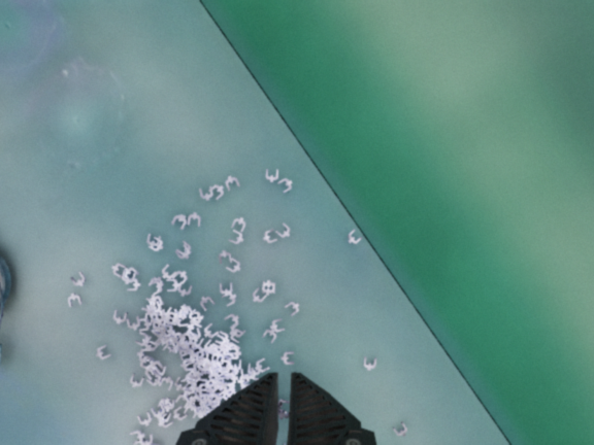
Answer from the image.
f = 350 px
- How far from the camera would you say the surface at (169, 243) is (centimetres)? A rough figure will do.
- Around 19 cm.
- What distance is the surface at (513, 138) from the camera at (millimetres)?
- Around 187 mm.
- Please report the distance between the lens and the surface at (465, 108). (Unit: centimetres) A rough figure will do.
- Around 19 cm.
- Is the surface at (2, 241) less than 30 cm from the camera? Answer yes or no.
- Yes.
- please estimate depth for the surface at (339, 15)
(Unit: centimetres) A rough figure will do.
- Around 19 cm.
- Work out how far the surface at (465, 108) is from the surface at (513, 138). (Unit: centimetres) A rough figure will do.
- Around 3 cm.
